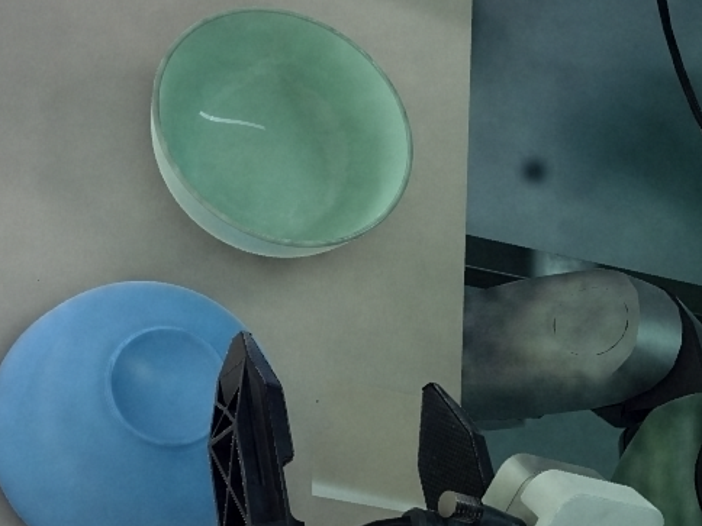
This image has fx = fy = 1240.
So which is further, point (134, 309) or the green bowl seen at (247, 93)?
The green bowl seen at (247, 93), it's more distant.
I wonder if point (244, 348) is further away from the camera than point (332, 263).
No
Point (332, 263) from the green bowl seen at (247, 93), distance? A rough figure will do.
They're about 10 centimeters apart.
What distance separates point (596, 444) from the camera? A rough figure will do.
It's roughly 160 centimeters from the lens.
